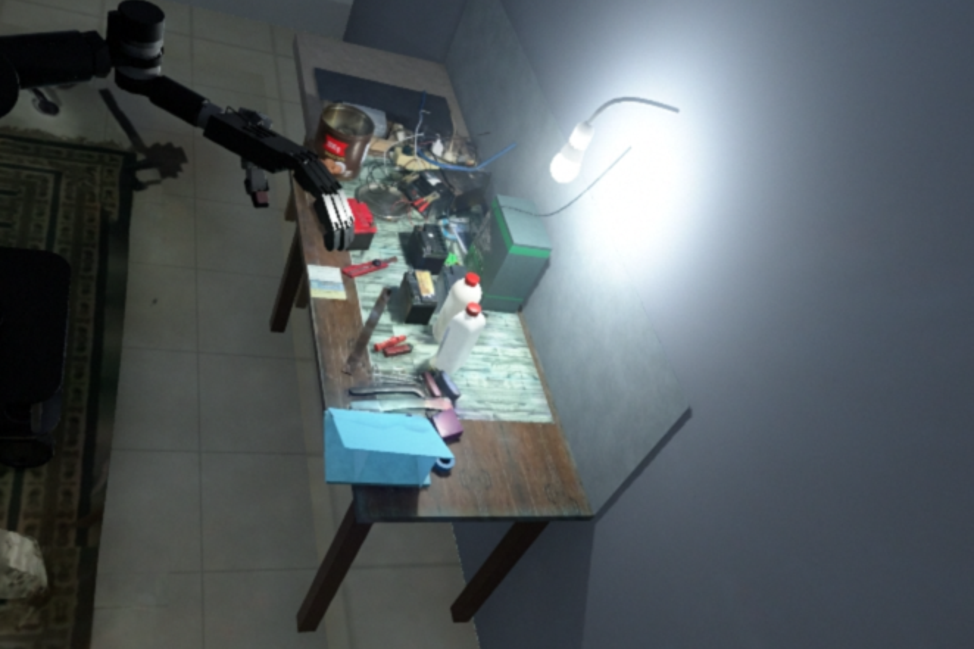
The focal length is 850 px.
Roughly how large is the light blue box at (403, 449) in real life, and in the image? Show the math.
Actual size: about 28.2 cm
Edge pixels: (323, 445), (451, 452)
Apparent size = sqrt((451 - 323)^2 + (452 - 445)^2) = 128 px
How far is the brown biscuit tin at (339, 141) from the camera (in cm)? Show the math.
Actual size: about 15.3 cm
Edge pixels: (315, 133), (367, 151)
Apparent size = sqrt((367 - 315)^2 + (151 - 133)^2) = 55 px
Distance = focal length * actual size / apparent size = 850 * 15.3 / 55 = 236.5 cm
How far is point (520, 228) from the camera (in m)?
2.190
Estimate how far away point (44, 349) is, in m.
2.151
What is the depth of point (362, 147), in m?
2.409
